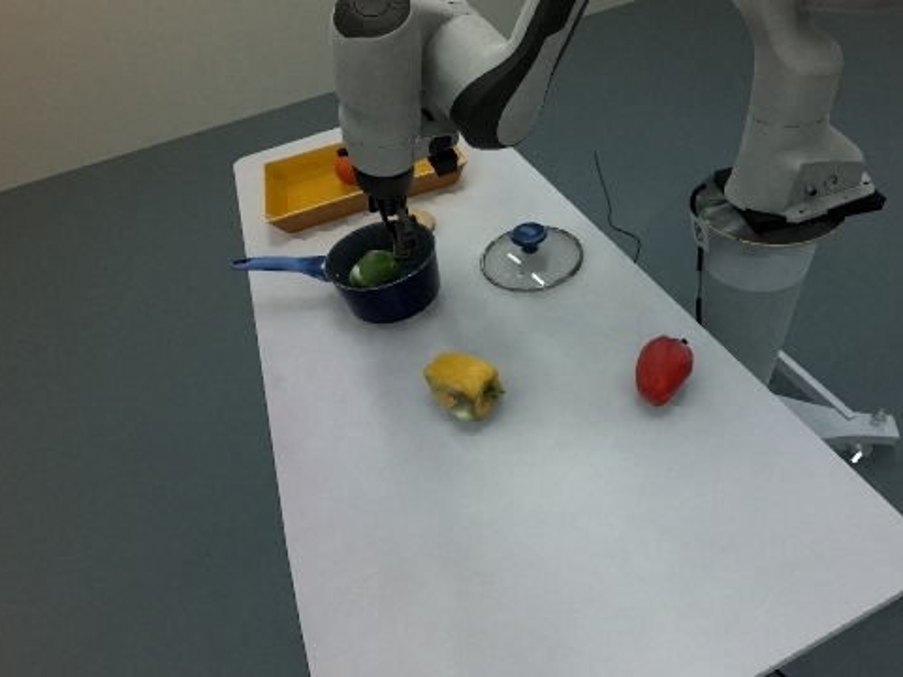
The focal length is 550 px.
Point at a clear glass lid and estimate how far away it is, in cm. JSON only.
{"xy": [561, 258], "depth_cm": 87.9}
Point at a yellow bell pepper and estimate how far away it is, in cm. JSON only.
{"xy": [475, 377], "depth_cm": 66.2}
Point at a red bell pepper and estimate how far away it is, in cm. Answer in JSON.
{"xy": [659, 386], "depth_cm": 63.8}
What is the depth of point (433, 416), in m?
0.715
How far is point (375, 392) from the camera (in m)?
0.759
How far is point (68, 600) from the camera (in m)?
1.419
